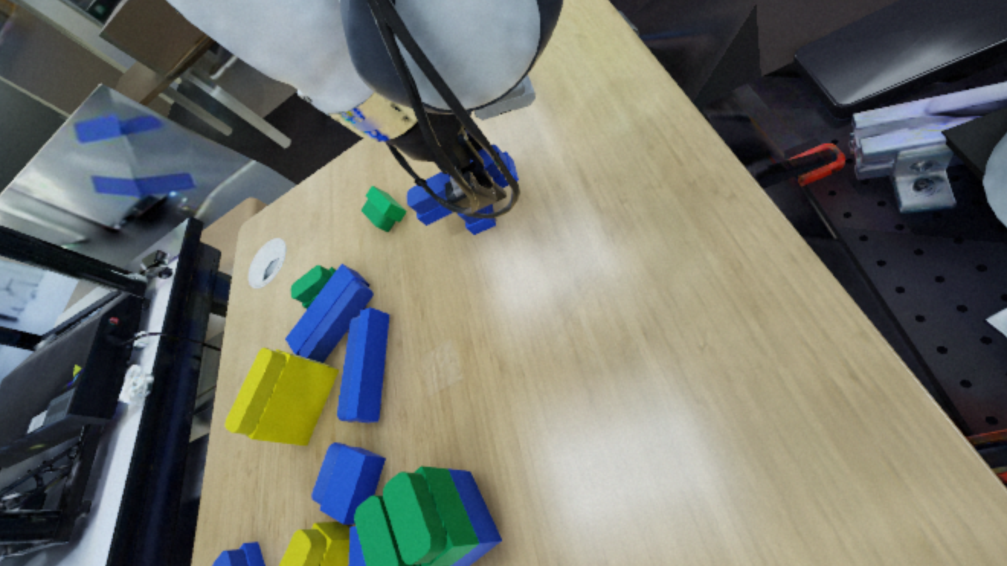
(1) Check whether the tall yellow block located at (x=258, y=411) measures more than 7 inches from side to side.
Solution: No
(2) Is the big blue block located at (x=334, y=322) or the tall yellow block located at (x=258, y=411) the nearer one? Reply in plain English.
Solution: Looks like the tall yellow block.
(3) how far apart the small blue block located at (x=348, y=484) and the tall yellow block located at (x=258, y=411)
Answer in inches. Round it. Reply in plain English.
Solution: Roughly 5 inches.
